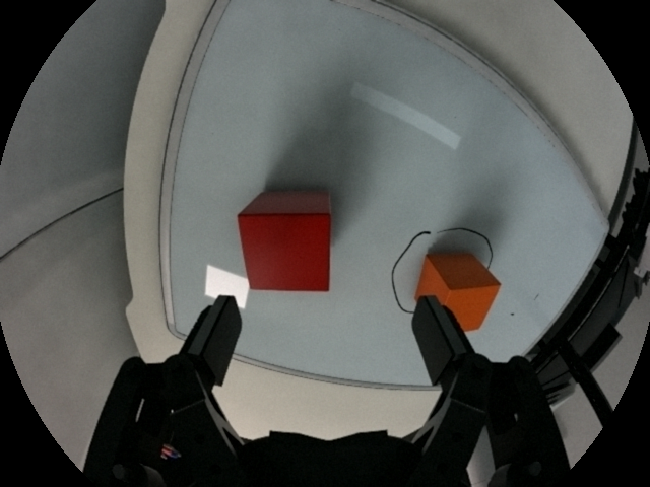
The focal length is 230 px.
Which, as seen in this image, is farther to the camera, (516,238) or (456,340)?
(516,238)

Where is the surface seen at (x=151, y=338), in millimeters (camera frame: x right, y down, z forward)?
(-276, 151, 272)

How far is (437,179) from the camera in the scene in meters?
0.155

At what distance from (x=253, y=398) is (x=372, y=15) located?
0.520 m

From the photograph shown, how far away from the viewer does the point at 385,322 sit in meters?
0.219

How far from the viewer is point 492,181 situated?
15.3 centimetres

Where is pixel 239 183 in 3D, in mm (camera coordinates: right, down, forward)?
(-63, -44, 157)

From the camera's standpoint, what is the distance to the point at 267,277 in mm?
132

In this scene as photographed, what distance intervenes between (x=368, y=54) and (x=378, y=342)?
10.46 inches

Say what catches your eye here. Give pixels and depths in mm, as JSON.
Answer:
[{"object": "red cube", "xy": [288, 254], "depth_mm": 125}]

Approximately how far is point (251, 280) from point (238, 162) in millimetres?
84

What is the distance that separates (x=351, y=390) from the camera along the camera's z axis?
31.0cm

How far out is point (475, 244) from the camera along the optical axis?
0.179 meters

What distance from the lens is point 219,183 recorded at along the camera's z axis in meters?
0.157

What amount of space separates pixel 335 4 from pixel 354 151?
0.115 metres

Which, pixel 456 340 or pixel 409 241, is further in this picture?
pixel 409 241

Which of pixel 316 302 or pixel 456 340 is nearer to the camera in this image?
pixel 456 340

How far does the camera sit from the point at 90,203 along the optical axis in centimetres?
18.7
